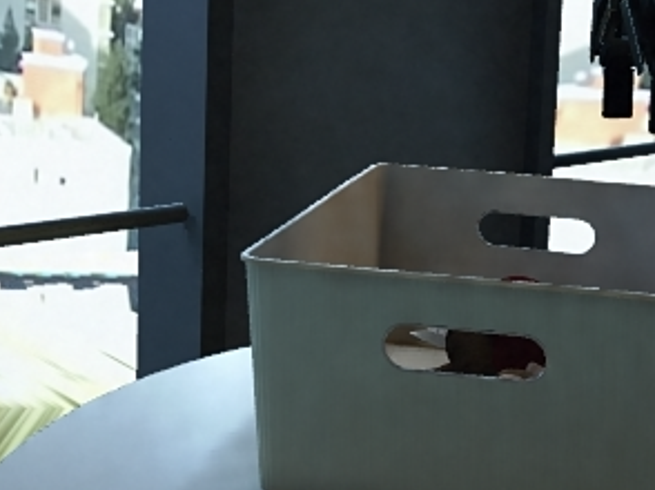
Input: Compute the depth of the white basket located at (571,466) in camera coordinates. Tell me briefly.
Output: Depth: 82.2 centimetres.
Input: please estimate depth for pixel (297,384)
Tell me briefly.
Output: Roughly 85.7 centimetres.
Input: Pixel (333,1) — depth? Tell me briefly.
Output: I'd say 263.1 centimetres.
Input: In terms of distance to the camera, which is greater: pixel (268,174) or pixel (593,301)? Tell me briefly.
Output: pixel (268,174)
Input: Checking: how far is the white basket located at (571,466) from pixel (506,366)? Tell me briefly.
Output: Straight line: 19.5 centimetres.
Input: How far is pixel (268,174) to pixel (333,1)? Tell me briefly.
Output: Roughly 36.6 centimetres.
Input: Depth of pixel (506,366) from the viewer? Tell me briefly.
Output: Estimated at 101.1 centimetres.
